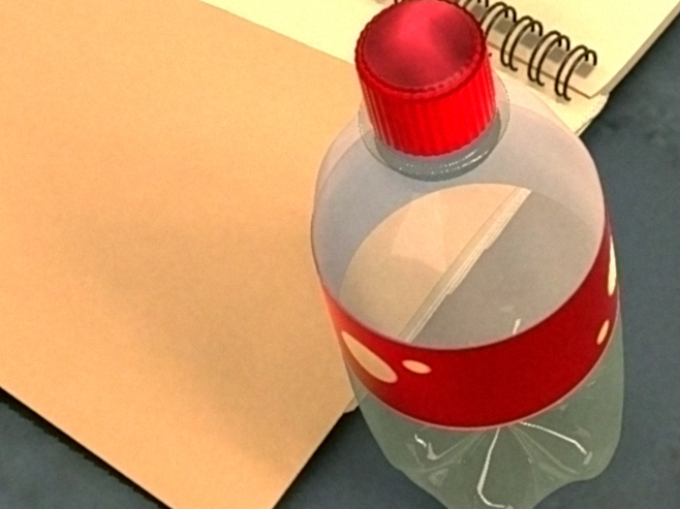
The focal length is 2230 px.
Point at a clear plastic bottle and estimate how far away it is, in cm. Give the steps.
Pixel: (452, 281)
Edges: (336, 333), (616, 272)
Size in the image = √((616 - 336)² + (333 - 272)²) = 287 px
Actual size ≈ 5.5 cm
Distance from the camera = focal length · actual size / size in the image = 2230 · 5.5 / 287 = 42.7 cm
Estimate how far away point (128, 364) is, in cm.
50.5
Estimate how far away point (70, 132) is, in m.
0.538
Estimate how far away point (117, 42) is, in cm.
55.7
